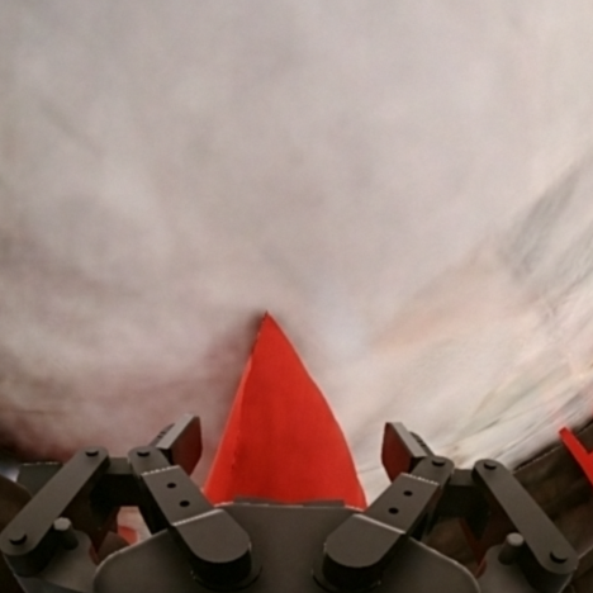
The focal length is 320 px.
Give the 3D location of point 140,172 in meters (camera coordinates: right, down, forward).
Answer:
(-0.061, -0.050, 0.110)

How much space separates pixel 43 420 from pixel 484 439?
61.9 centimetres

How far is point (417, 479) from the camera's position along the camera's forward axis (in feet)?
0.244

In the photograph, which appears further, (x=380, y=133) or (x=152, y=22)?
(x=380, y=133)

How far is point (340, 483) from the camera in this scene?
0.551 ft

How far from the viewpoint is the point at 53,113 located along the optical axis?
0.275 ft

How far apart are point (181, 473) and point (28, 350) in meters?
0.156

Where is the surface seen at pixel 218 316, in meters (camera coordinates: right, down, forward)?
(-0.041, 0.010, 0.166)

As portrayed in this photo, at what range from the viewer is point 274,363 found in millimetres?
153

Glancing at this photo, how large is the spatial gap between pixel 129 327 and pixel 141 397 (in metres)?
0.069

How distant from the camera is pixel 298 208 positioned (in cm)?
13.6

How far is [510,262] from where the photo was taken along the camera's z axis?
18.2cm

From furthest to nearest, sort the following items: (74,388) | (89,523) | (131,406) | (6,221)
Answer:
(131,406)
(74,388)
(6,221)
(89,523)

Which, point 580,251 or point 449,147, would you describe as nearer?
point 449,147

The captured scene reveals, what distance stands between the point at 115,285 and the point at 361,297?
0.425 feet

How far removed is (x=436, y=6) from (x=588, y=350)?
486 mm

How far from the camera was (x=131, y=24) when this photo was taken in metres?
0.073

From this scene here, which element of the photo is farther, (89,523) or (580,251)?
(580,251)

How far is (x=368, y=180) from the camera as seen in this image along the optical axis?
0.132 metres

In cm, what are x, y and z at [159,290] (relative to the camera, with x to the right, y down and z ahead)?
(-6.7, -0.4, 14.8)

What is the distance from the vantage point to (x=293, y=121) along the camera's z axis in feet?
0.363

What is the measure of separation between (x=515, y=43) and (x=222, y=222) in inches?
6.35

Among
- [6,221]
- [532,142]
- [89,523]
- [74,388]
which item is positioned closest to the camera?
[89,523]
